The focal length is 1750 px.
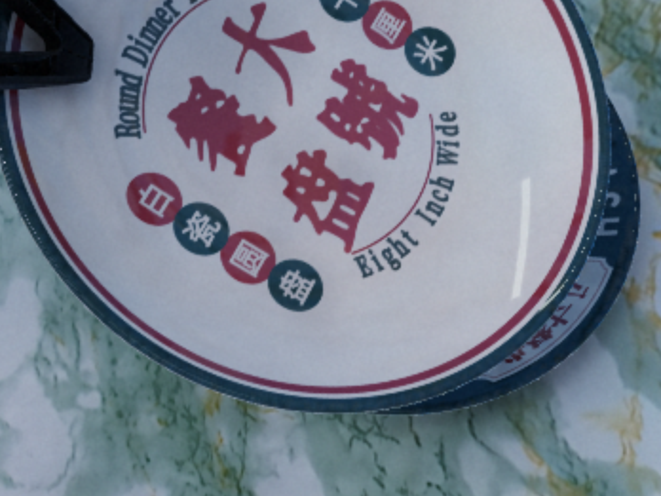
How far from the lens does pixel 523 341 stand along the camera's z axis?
1.767 feet

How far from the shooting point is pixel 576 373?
0.660 meters

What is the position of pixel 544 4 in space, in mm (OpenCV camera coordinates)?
(72, -82, 582)

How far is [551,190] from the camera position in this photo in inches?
22.34

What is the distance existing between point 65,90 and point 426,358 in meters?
0.135

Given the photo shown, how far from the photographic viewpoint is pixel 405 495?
631mm

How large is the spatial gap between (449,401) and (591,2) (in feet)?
0.694

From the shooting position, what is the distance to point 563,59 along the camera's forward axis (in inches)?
22.80

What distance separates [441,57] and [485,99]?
2.0 cm

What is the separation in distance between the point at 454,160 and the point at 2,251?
18.7cm

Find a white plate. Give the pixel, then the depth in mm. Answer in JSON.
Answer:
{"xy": [276, 67], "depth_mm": 564}

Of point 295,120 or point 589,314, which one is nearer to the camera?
point 295,120

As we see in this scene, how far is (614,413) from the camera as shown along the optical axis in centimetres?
65.3

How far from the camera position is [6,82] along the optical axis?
507 mm

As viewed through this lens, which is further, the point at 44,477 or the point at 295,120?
the point at 44,477

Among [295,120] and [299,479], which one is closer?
[295,120]

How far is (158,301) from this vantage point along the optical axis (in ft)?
1.706

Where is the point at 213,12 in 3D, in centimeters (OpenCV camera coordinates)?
(-3.7, -7.5, 56.3)
